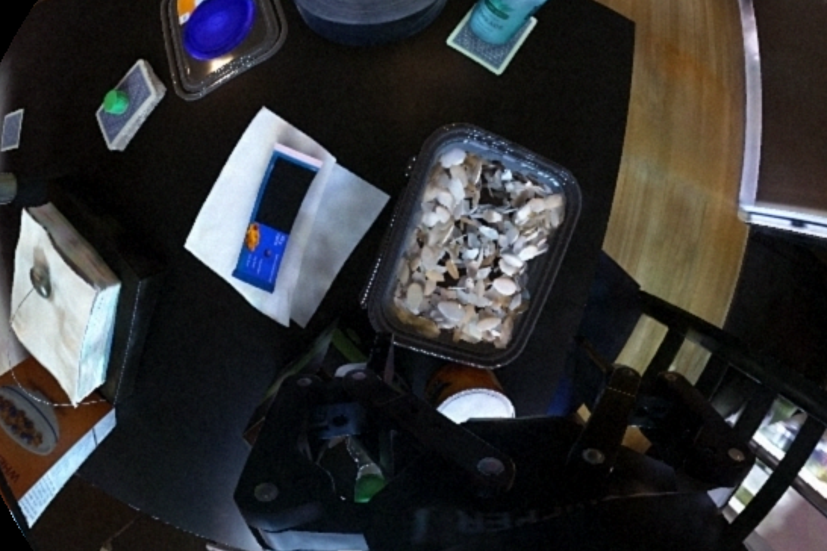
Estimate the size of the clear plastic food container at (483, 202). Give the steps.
Actual size ≈ 18.8 cm
Edges: (430, 355), (511, 140)
Size in pixels = √((511 - 430)² + (355 - 140)²) = 230 px
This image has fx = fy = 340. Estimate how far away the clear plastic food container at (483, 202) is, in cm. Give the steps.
Depth = focal length × actual size / size in pixels = 340 × 18.8 / 230 = 27.8 cm
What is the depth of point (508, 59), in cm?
28.2
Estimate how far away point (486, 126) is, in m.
0.300
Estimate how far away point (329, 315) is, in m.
0.326
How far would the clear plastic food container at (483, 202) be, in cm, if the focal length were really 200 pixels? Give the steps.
Depth = focal length × actual size / size in pixels = 200 × 18.8 / 230 = 16.3 cm
